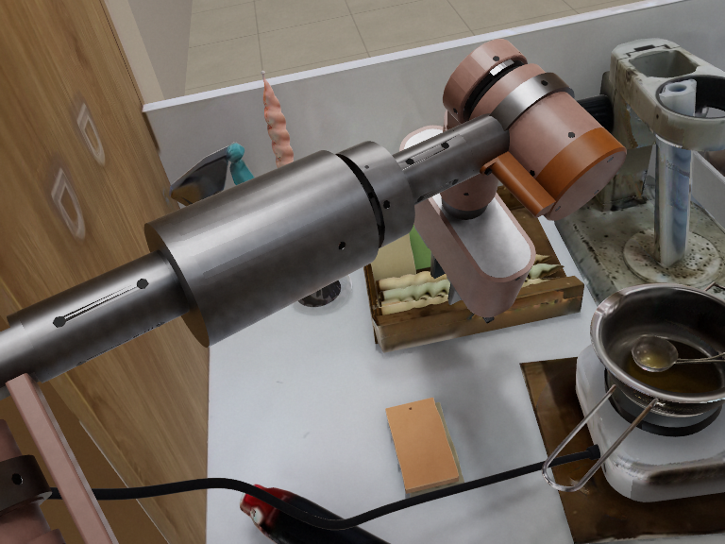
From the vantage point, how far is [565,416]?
62.8cm

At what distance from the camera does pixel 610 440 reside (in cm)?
53.9

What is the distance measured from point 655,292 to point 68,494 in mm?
488

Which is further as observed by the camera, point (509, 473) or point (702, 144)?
point (702, 144)

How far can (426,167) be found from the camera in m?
0.323

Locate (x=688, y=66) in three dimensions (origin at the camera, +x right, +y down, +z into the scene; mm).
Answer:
(336, -212, 675)

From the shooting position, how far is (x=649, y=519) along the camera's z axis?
21.44 inches

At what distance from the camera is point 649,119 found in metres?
0.636

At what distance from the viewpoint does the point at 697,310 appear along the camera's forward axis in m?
0.556

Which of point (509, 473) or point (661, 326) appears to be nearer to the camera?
point (509, 473)

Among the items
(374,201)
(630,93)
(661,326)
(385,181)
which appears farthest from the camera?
(630,93)

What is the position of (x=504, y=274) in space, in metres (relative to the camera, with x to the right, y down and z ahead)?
(0.103, 0.002, 0.474)

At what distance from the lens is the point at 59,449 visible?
23.9cm

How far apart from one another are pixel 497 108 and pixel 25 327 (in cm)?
24.6

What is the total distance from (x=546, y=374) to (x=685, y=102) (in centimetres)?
29.6

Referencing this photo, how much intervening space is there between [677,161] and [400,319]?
1.056ft

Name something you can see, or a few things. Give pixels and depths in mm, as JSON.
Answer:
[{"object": "black power cable", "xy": [266, 496], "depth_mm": 420}, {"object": "upright cylinder", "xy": [667, 157], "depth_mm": 656}, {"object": "metal melting pot", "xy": [672, 320], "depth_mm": 573}, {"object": "peach slab", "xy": [421, 437], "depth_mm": 619}, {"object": "metal spoon", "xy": [650, 347], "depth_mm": 565}]

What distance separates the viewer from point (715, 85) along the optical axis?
2.097ft
